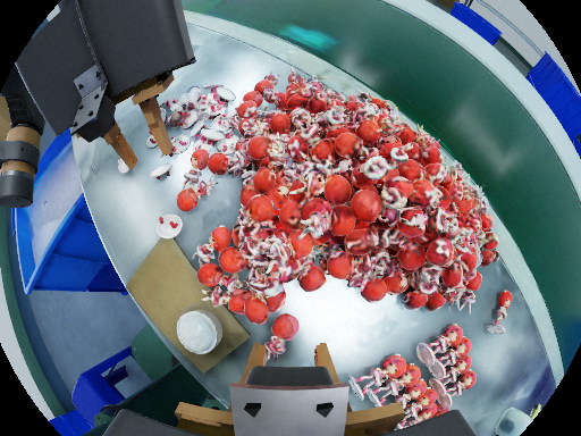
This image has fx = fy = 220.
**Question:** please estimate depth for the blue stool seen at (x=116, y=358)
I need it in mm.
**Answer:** 535 mm

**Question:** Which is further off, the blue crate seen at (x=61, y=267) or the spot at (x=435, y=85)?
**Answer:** The blue crate seen at (x=61, y=267)

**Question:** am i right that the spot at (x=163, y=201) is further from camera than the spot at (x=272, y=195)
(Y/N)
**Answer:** Y

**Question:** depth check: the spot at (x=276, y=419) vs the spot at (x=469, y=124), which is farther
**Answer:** The spot at (x=469, y=124)

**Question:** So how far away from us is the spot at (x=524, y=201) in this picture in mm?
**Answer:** 195 mm

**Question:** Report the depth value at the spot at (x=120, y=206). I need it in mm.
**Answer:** 189 mm

